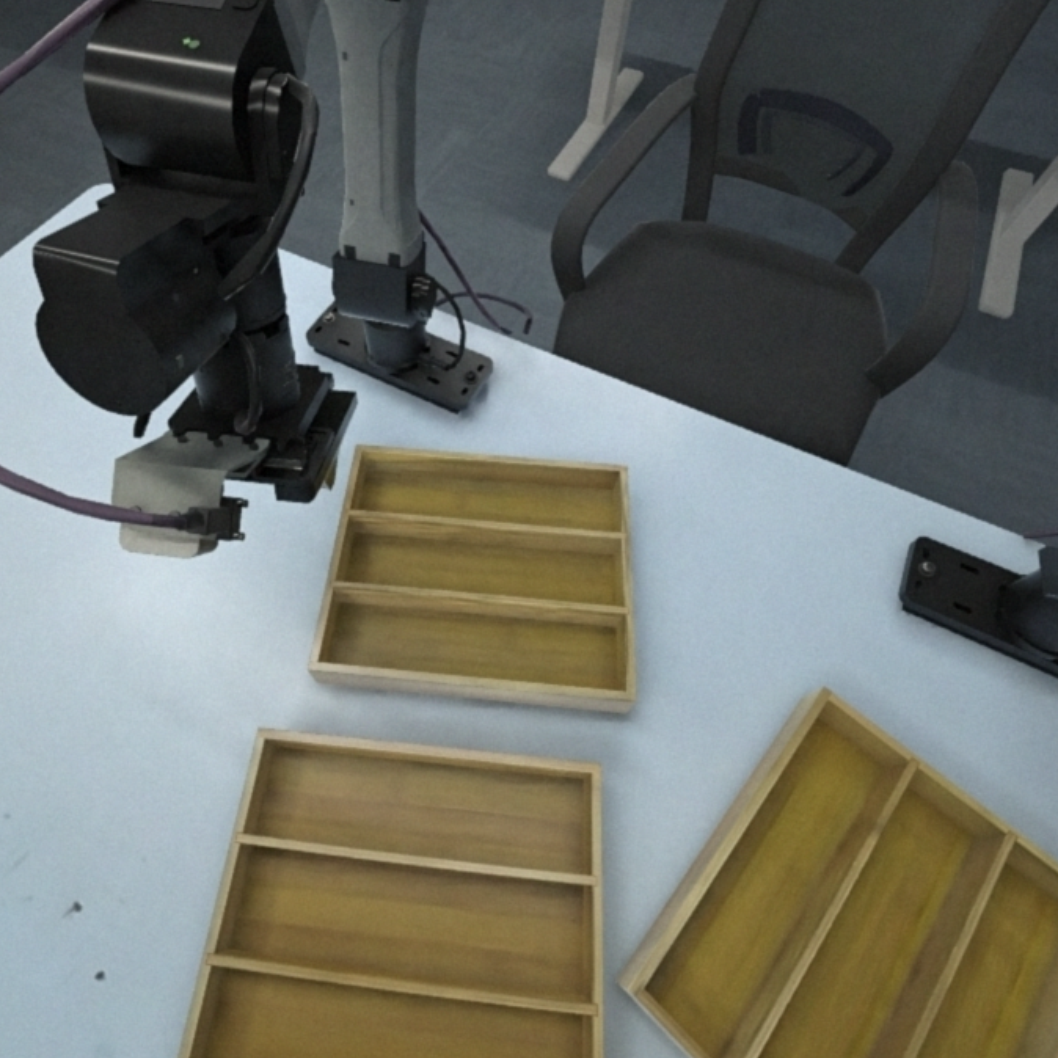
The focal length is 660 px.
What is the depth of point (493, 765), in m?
0.487
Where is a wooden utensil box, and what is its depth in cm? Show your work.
Pixel: (495, 562)
Endpoints: (331, 560), (632, 589)
Size in the image = sqrt((632 - 331)**2 + (589 - 560)**2) = 302 px
True size ~ 25.2 cm
Distance = focal length * true size / size in the image = 660 * 25.2 / 302 = 55.1 cm
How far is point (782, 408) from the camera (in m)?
0.996
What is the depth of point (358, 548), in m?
0.602
